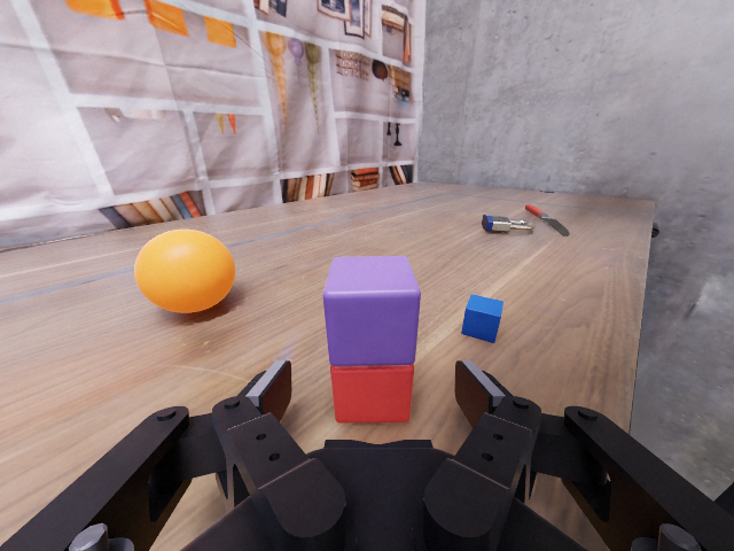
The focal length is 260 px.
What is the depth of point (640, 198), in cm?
71.2
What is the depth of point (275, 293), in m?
0.278
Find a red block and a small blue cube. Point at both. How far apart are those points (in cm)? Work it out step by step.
Red block: at (357, 383), depth ≈ 13.1 cm
Small blue cube: at (476, 323), depth ≈ 20.2 cm
Difference across the image ≈ 9.0 cm
Depth difference = 20.2 - 13.1 = 7.1 cm
Total distance = sqrt(difference across the image^2 + depth difference^2) = sqrt(9.0^2 + 7.1^2) = 11.5 cm
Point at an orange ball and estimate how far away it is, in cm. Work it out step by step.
Pixel: (192, 261)
Opposite edges: (184, 229), (184, 313)
Span in pixels = 313 - 229 = 84 px
True span ≈ 7.1 cm
Distance = focal length * true span / span in pixels = 260 * 7.1 / 84 = 22.0 cm
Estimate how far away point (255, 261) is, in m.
0.360
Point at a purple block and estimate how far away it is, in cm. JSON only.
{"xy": [352, 294], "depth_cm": 10.9}
